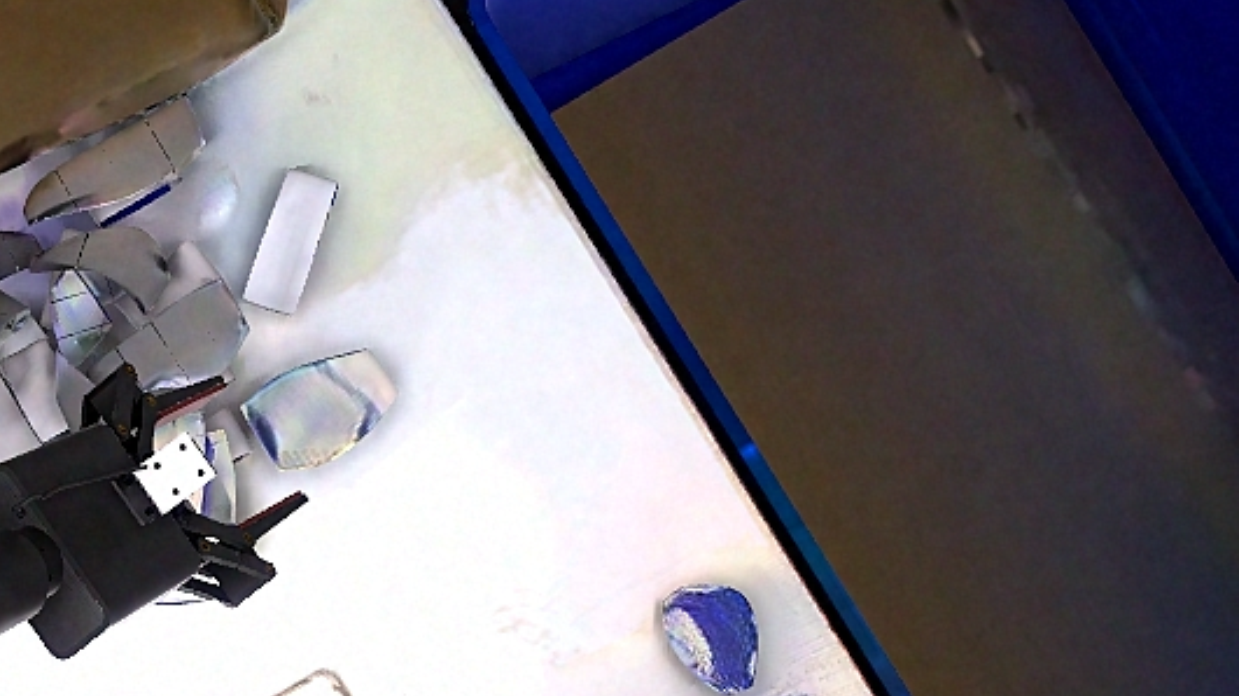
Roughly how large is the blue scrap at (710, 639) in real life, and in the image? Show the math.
Actual size ~ 5.9 cm
Edges: (710, 584), (710, 686)
Apparent size = 686 - 584 = 102 px
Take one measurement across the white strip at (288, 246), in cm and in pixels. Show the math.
Actual size ~ 8.4 cm
Edges: (266, 310), (314, 175)
Apparent size = sqrt((314 - 266)**2 + (310 - 175)**2) = 143 px
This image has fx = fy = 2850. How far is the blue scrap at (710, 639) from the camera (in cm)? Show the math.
Depth = focal length * actual size / apparent size = 2850 * 5.9 / 102 = 164.9 cm
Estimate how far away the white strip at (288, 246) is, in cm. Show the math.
Depth = focal length * actual size / apparent size = 2850 * 8.4 / 143 = 167.4 cm
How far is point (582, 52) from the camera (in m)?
2.09
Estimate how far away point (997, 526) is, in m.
2.00
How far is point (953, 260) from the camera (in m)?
2.02
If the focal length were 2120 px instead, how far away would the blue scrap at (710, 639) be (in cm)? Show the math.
Depth = focal length * actual size / apparent size = 2120 * 5.9 / 102 = 122.6 cm
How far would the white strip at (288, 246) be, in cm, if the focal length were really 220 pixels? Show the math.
Depth = focal length * actual size / apparent size = 220 * 8.4 / 143 = 12.9 cm
